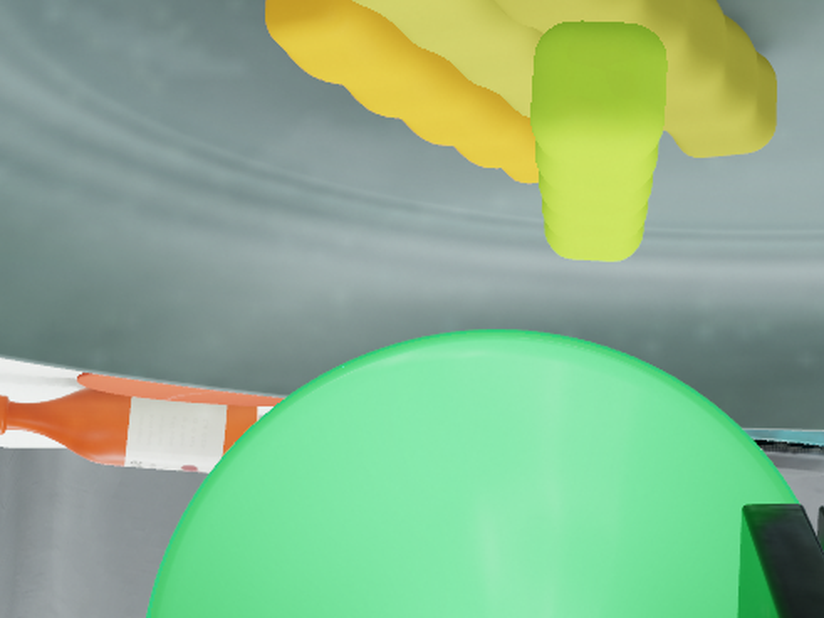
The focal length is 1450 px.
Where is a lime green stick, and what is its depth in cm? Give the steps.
Position in the image: (610, 69)
Endpoints: (535, 137), (658, 144)
Size in the image = sqrt((658 - 535)**2 + (144 - 137)**2) = 123 px
Actual size ~ 1.1 cm
Distance from the camera = focal length * actual size / size in the image = 1450 * 1.1 / 123 = 13.0 cm
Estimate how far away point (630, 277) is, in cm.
26.5
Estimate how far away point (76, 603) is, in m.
1.59
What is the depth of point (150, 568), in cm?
156.3
